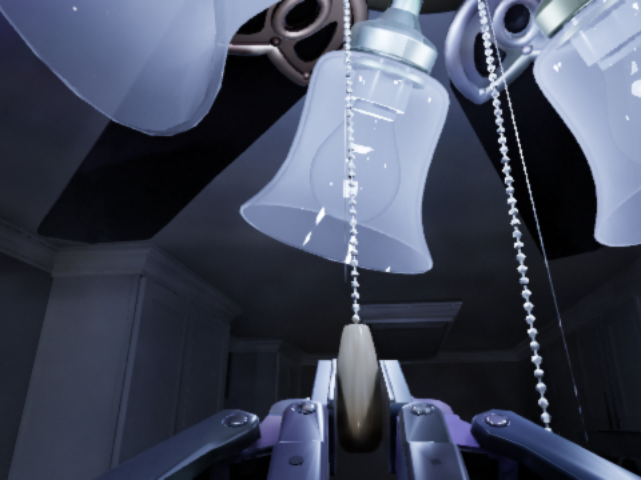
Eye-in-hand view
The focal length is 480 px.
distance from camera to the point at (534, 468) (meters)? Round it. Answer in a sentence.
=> The depth of the point at (534, 468) is 0.10 m.
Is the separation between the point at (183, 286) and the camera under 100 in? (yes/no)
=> Yes.
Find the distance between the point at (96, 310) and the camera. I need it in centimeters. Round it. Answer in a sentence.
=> Along the camera's viewing axis, the point at (96, 310) is 160 cm out.
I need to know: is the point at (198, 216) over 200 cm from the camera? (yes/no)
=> No.
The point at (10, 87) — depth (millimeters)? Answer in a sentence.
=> The point at (10, 87) is at a depth of 863 mm.
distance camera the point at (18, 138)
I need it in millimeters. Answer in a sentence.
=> From where the picture was taken, the point at (18, 138) is about 1014 mm away.
